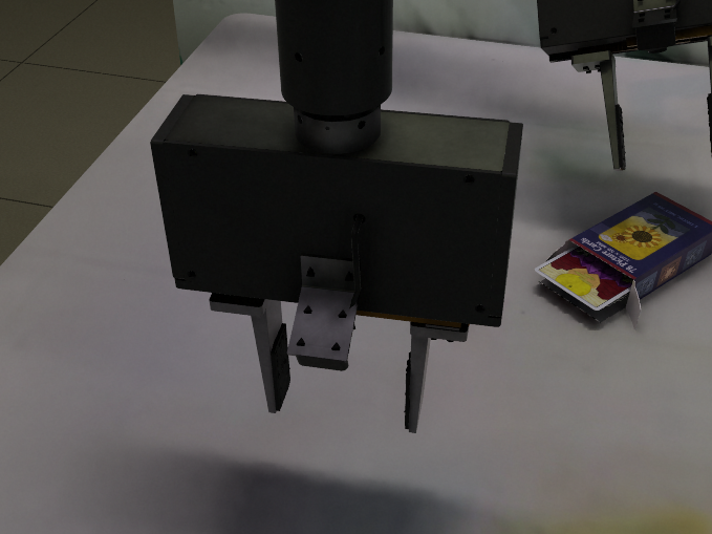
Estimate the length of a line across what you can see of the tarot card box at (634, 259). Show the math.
True size ≈ 6.5 cm
Edges: (598, 222), (661, 286)
Size in the image = √((661 - 598)² + (286 - 222)²) = 90 px
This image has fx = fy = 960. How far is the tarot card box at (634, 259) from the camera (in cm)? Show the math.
Distance = focal length × true size / size in the image = 960 × 6.5 / 90 = 69.3 cm
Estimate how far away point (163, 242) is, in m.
0.743
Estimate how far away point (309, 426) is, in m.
0.594
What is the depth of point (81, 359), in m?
0.641
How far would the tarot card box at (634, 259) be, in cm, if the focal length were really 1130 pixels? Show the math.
Distance = focal length × true size / size in the image = 1130 × 6.5 / 90 = 81.6 cm
